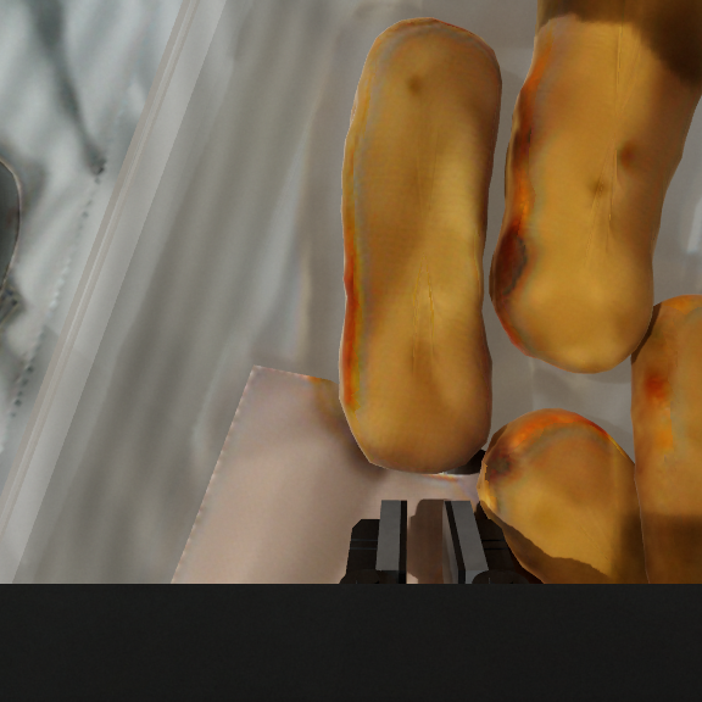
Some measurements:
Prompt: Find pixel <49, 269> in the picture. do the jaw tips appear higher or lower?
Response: lower

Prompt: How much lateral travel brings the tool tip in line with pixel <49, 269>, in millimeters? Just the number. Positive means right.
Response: -100

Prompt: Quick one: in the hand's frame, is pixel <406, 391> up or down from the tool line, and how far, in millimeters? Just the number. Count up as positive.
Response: 39

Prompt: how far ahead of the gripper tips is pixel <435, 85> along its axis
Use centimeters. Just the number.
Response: 3

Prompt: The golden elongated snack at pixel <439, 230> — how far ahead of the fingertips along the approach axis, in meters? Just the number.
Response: 0.02

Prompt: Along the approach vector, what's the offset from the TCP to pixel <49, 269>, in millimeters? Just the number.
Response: 29

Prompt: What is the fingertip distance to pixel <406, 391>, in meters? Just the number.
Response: 0.04

